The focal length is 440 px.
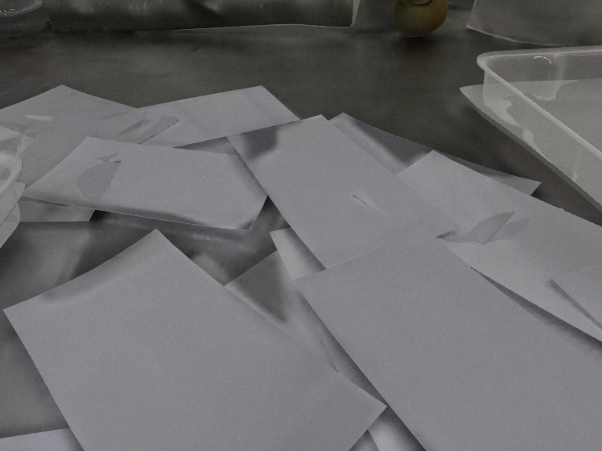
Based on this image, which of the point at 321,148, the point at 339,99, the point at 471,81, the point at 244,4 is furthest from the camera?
the point at 244,4

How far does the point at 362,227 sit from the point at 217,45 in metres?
0.300

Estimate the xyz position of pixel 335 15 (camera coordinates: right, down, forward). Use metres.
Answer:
(0.032, -0.198, 0.420)

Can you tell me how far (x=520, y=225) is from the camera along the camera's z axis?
0.193 metres

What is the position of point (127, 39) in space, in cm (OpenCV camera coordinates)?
(-17.2, -18.4, 42.5)

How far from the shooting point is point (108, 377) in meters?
0.131

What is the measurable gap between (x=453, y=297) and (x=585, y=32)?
33.2 cm

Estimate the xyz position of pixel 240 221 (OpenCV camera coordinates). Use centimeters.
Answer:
(-2.7, -0.2, 19.4)

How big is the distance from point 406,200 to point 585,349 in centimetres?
8.5

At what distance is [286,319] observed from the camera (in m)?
0.153

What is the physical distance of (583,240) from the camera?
186mm

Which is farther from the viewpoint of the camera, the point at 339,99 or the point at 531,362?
the point at 339,99

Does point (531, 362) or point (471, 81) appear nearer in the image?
point (531, 362)

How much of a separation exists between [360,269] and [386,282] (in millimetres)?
10

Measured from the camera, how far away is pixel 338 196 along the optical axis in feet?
0.666

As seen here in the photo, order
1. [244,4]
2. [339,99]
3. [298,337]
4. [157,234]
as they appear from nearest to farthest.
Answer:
[298,337] < [157,234] < [339,99] < [244,4]

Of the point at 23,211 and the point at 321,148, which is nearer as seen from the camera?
the point at 23,211

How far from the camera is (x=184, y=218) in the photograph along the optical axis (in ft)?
0.644

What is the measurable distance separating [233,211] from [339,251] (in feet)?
0.184

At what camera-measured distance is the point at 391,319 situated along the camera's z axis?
0.149 metres

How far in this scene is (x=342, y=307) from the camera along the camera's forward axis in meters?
0.150

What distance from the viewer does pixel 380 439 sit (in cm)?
12.1

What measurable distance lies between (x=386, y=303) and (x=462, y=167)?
103 millimetres
